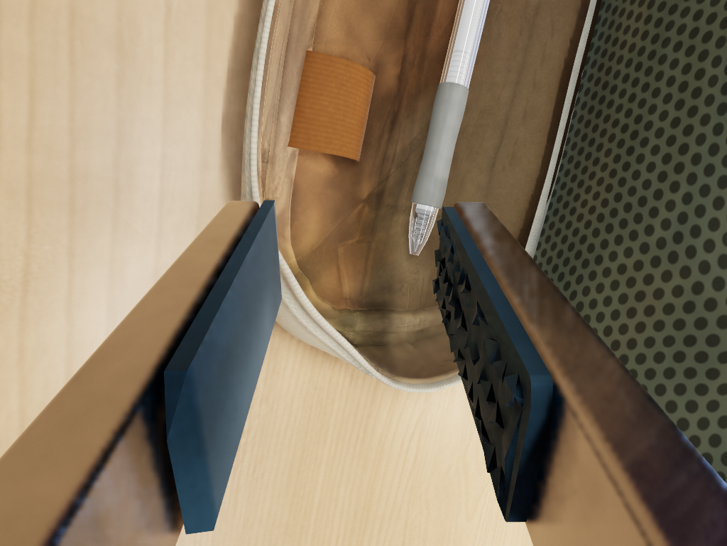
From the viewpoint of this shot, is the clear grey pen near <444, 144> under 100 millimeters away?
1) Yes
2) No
2)
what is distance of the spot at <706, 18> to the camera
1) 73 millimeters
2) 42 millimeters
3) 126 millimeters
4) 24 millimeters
3)
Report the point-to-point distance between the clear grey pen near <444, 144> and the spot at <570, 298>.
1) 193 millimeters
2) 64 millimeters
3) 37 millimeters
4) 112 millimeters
2)
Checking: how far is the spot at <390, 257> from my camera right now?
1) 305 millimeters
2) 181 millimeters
2)
